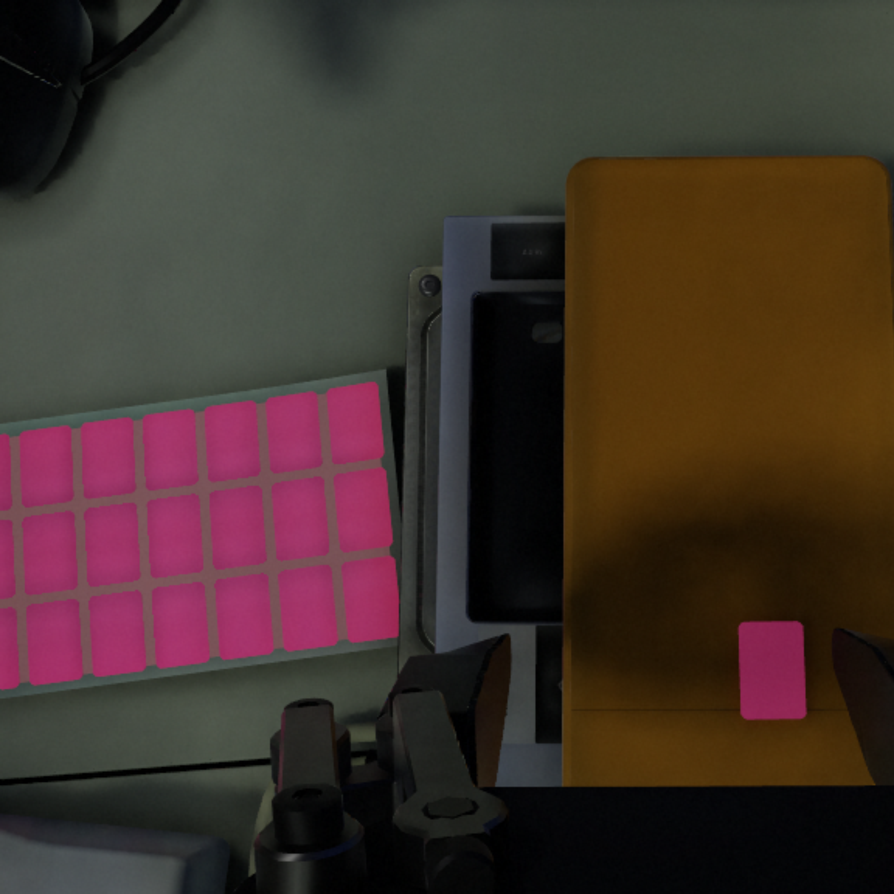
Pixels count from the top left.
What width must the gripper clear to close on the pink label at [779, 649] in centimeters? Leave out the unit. 1.2
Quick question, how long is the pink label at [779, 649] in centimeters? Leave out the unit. 1.9
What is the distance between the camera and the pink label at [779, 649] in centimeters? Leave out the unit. 25.0
